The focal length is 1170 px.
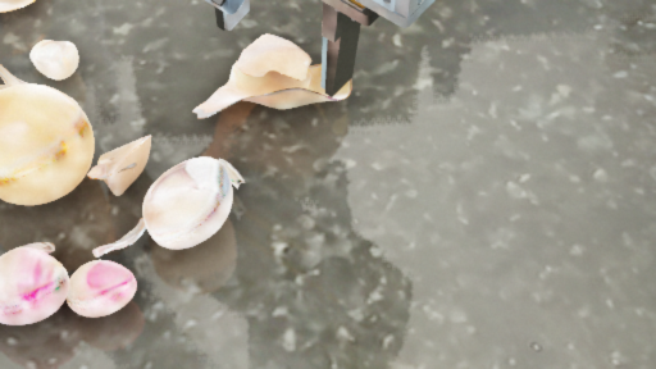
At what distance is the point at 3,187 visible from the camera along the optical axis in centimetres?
49.2

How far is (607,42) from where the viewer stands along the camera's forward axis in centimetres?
59.4

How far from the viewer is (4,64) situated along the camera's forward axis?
1.883 ft

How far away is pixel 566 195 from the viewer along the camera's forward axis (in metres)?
0.538

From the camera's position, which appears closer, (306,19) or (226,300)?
(226,300)

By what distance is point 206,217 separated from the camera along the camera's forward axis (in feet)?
1.603

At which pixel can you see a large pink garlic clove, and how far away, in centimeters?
(27, 273), 46.8 centimeters

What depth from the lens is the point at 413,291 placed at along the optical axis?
50.7cm

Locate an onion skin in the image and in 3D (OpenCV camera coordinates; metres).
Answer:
[265, 80], at (-0.030, -0.051, 0.571)

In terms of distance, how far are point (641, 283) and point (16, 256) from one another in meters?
0.268

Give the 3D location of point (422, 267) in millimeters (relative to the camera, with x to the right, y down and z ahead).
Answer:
(41, 36, 514)

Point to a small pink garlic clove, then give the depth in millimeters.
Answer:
(108,291), 476 millimeters

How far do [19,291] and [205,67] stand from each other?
0.533 feet

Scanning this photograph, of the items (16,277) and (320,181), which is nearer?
(16,277)

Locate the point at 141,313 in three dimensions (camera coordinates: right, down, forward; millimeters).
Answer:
(-79, 55, 497)

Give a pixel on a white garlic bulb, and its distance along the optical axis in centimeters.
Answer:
(177, 217), 48.8 centimeters

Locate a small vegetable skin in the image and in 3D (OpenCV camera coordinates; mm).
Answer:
(113, 158), at (-94, -12, 513)

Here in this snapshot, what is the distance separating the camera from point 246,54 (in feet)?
1.863

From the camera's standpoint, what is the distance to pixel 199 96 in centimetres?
56.6

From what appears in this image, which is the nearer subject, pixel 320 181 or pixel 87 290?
pixel 87 290

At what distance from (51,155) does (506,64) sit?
0.231 m

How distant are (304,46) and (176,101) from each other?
7.2 centimetres
